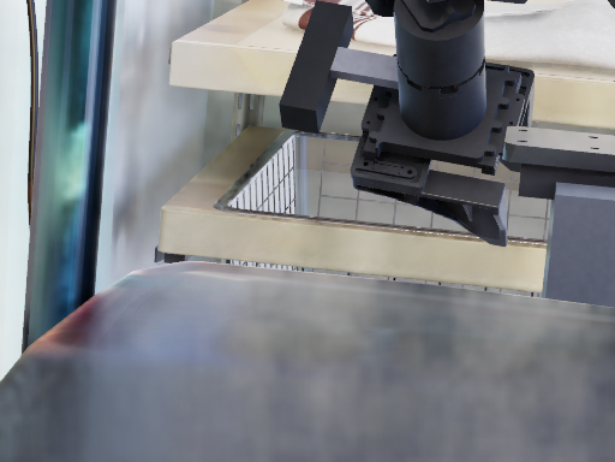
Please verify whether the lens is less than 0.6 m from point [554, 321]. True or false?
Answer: false
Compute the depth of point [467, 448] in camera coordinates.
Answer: 0.853 m
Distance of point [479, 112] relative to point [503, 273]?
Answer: 0.242 m
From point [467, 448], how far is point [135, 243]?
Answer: 1.098 m
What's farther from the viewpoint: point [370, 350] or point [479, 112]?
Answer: point [479, 112]
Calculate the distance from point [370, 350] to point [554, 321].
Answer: 0.116 m
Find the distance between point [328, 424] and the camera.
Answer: 0.867 m
